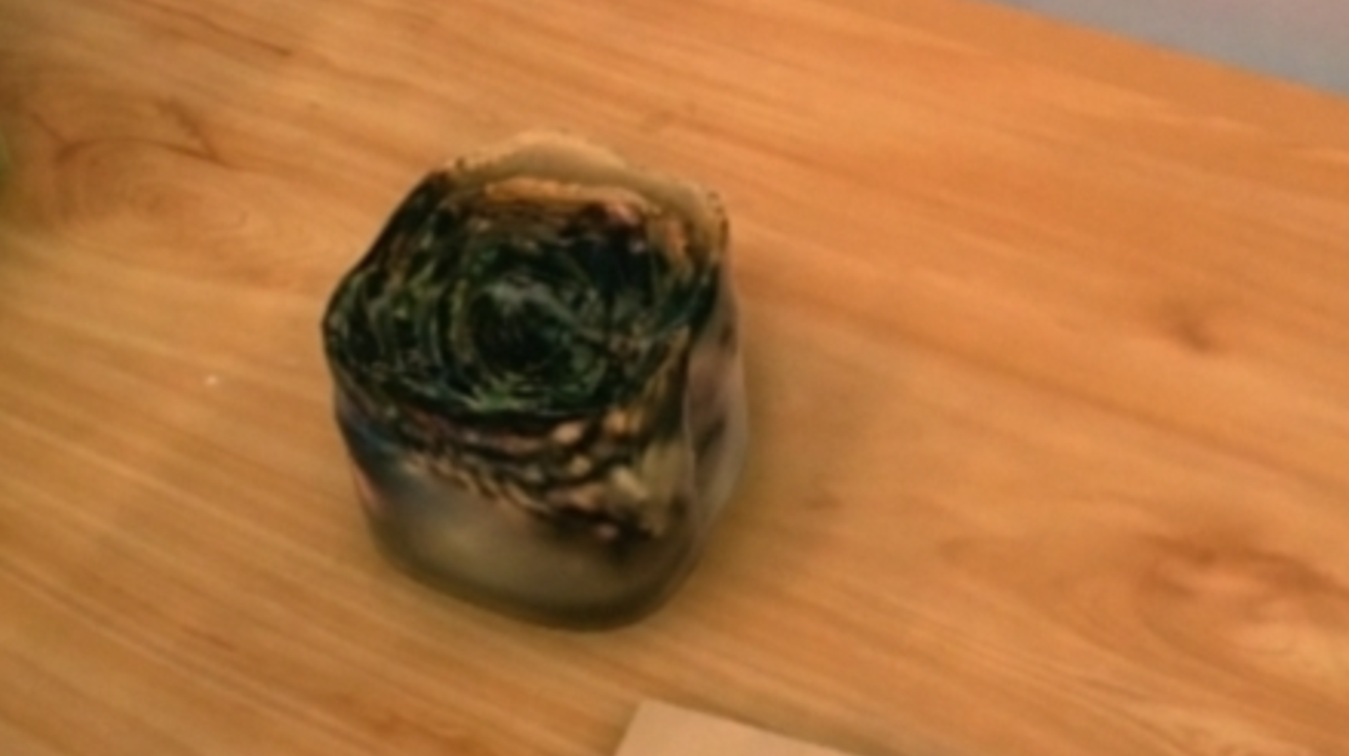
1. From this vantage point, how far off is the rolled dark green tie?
46.2 cm.
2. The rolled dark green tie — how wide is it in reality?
8.4 cm.
